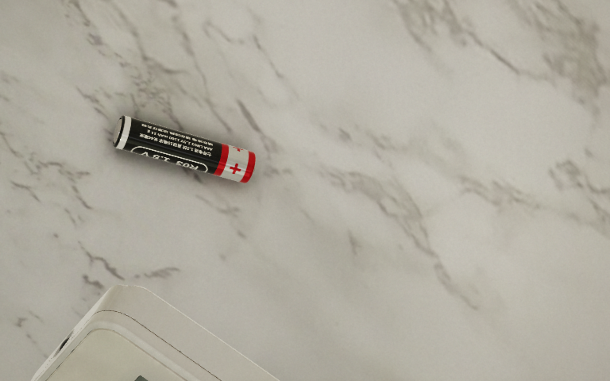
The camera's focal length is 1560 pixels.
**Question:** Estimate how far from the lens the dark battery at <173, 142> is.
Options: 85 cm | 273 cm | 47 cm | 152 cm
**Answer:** 47 cm

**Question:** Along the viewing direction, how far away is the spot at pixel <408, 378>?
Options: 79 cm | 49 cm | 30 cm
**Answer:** 49 cm

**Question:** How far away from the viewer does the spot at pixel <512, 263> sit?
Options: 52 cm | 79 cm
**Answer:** 52 cm

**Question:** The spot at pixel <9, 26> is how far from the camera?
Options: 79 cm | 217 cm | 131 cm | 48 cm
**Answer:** 48 cm

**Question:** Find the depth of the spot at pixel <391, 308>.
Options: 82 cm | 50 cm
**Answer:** 50 cm

